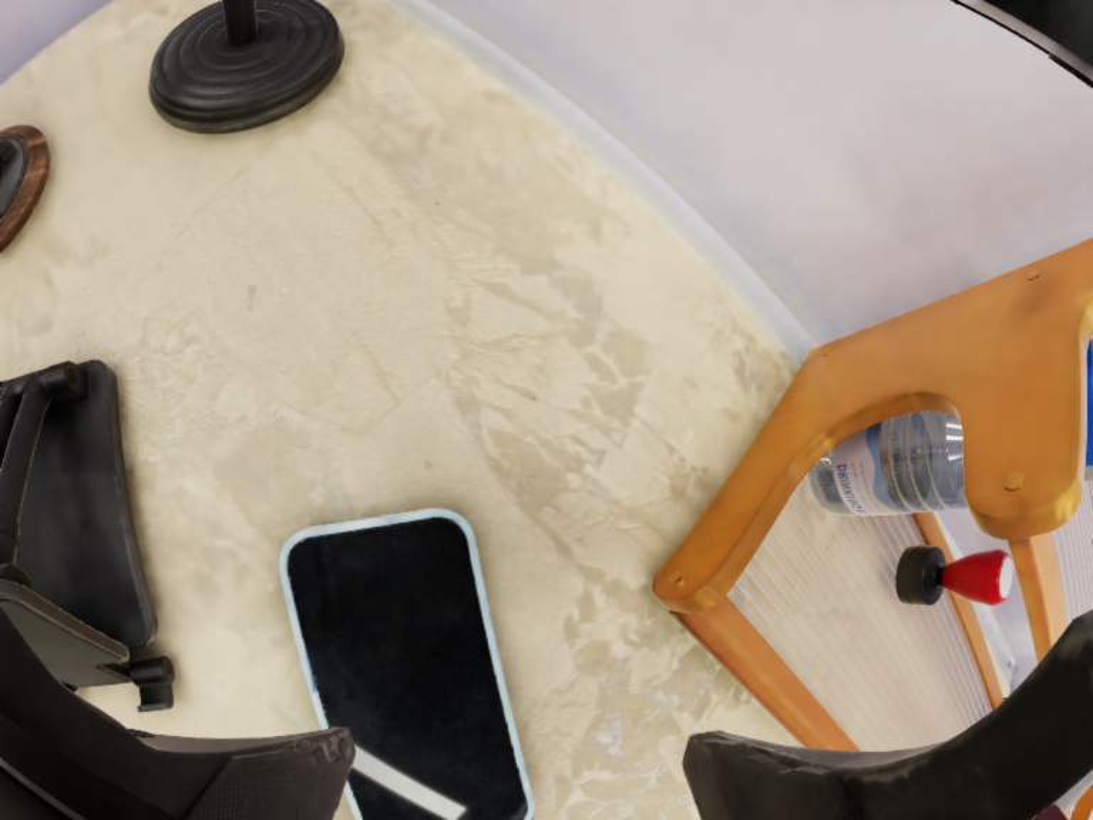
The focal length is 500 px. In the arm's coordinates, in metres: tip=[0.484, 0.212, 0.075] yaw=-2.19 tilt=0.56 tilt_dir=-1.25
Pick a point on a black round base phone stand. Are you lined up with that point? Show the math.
Black round base phone stand: pixel (251, 86)
Where the gripper would land: (471, 661)
Offset right in the picture: about -0.122 m
Offset up in the picture: about 0.249 m
Picture right, in the arm's axes = (cos(yaw), sin(yaw)) = (cos(-2.19), sin(-2.19)) = (-0.580, -0.814)
Picture up, in the arm's axes = (-sin(yaw), cos(yaw)) = (0.814, -0.580)
Move = offset right * picture right + offset up * picture up = -0.122 * (-0.580, -0.814) + 0.249 * (0.814, -0.580) = (0.273, -0.045) m
Target = tip + move = (0.484, 0.212) + (0.273, -0.045) = (0.757, 0.167) m
Length of the move = sqrt(0.273^2 + (-0.045)^2) = 0.277 m
Lined up (within 0.02 m)? 0.277 >= 0.02, so no
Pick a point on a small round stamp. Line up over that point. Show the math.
Small round stamp: pixel (981, 574)
Where the gripper would land: (471, 661)
Offset right in the picture: about 0.272 m
Offset up in the picture: about 0.006 m
Picture right, in the arm's axes = (cos(yaw), sin(yaw)) = (cos(-2.19), sin(-2.19)) = (-0.580, -0.814)
Picture up, in the arm's axes = (-sin(yaw), cos(yaw)) = (0.814, -0.580)
Move = offset right * picture right + offset up * picture up = 0.272 * (-0.580, -0.814) + 0.006 * (0.814, -0.580) = (-0.153, -0.225) m
Target = tip + move = (0.484, 0.212) + (-0.153, -0.225) = (0.331, -0.013) m
Length of the move = sqrt((-0.153)^2 + (-0.225)^2) = 0.272 m
Lined up to begin with (within 0.02 m)? 0.272 >= 0.02, so no
